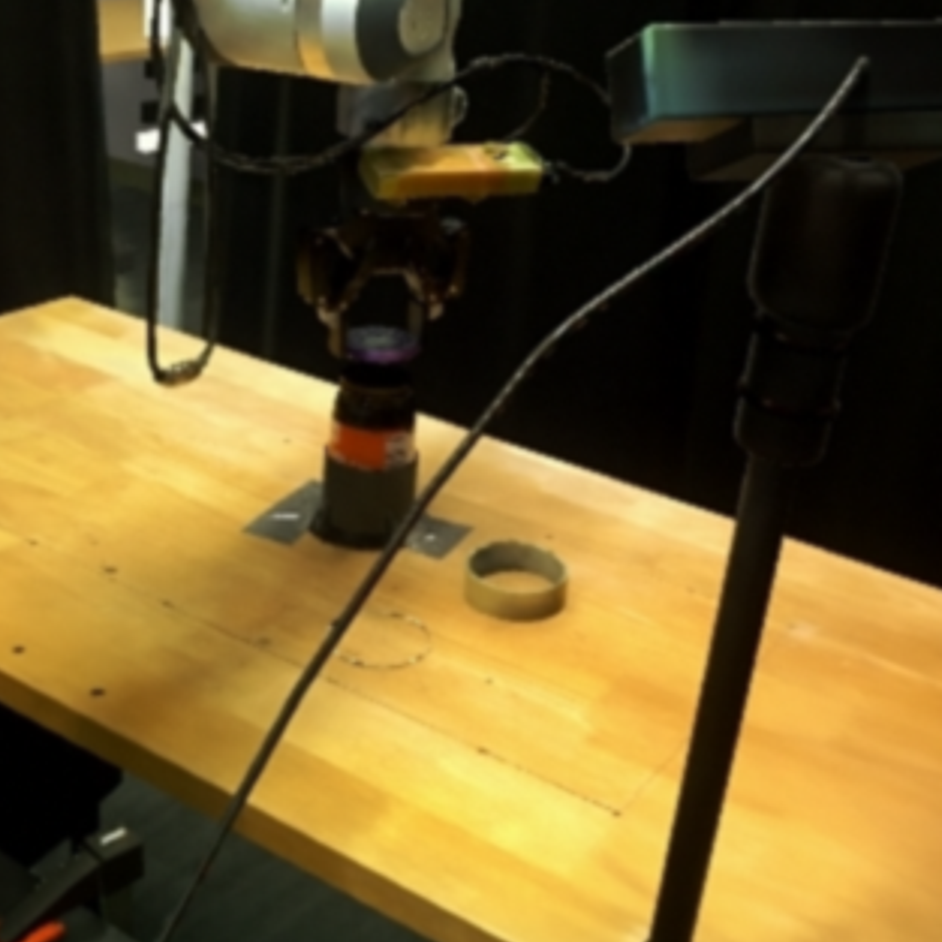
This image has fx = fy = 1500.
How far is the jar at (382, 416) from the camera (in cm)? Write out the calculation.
True size ≈ 6.8 cm
Edges: (331, 416), (414, 416)
Apparent size = 414 - 331 = 83 px
Depth = focal length * true size / apparent size = 1500 * 6.8 / 83 = 122.9 cm
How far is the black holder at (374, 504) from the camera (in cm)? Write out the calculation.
True size ≈ 6.8 cm
Edges: (361, 550), (363, 469)
Apparent size = sqrt((363 - 361)^2 + (550 - 469)^2) = 81 px
Depth = focal length * true size / apparent size = 1500 * 6.8 / 81 = 125.9 cm
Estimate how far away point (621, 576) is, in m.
1.237
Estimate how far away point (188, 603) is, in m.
1.144
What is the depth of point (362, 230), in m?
1.160
